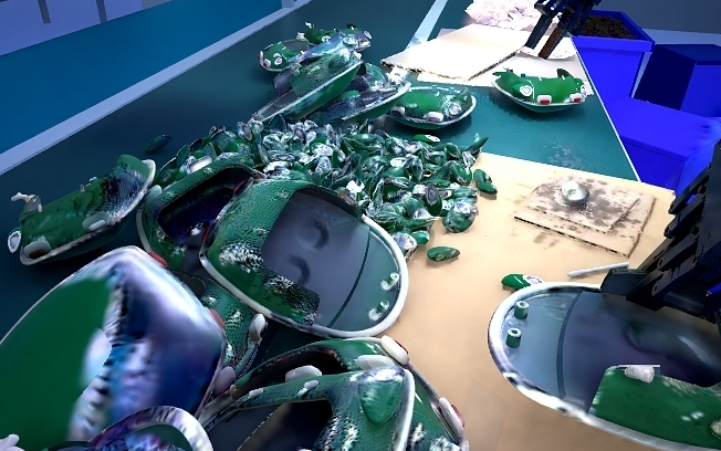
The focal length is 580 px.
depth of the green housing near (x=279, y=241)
0.512 metres.
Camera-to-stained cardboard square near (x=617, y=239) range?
0.630 metres.
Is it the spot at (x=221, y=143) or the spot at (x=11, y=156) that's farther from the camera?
The spot at (x=11, y=156).
